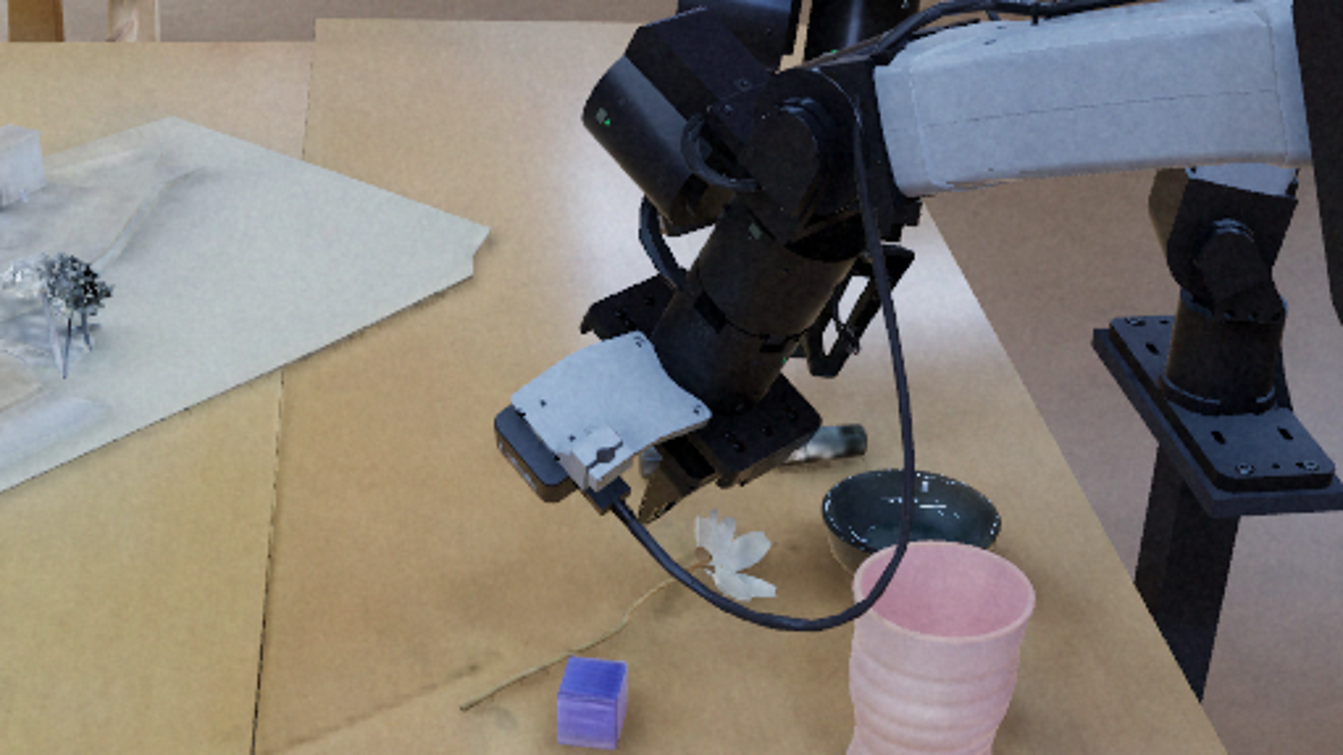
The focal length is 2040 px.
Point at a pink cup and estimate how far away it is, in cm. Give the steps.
Location: (947, 595)
Edge pixels: (849, 660), (1011, 698)
Apparent size = √((1011 − 849)² + (698 − 660)²) = 166 px
True size ≈ 7.1 cm
Depth = focal length × true size / apparent size = 2040 × 7.1 / 166 = 87.3 cm
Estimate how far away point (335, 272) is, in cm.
131.7
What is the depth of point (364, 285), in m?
1.303
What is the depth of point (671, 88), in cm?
83.1
